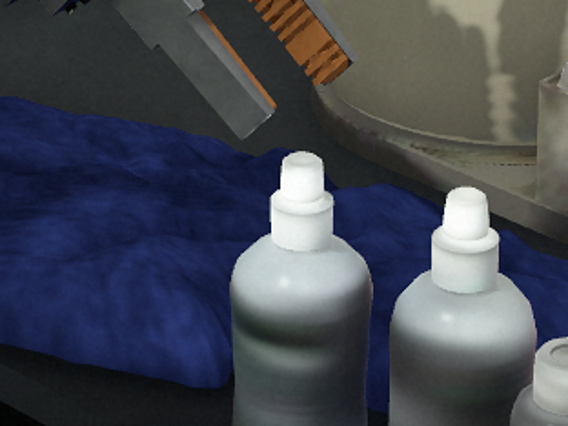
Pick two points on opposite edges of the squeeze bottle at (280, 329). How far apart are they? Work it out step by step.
True size ≈ 4.4 cm
Edge pixels: (231, 329), (369, 329)
Size in pixels = 369 - 231 = 138 px
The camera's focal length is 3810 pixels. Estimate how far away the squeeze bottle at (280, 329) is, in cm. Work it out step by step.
Distance = focal length * true size / size in pixels = 3810 * 4.4 / 138 = 121.5 cm
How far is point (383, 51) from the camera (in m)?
1.408
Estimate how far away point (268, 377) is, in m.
1.212
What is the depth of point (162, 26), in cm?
118.6
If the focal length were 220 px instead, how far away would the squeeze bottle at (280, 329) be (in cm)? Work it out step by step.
Distance = focal length * true size / size in pixels = 220 * 4.4 / 138 = 7.0 cm
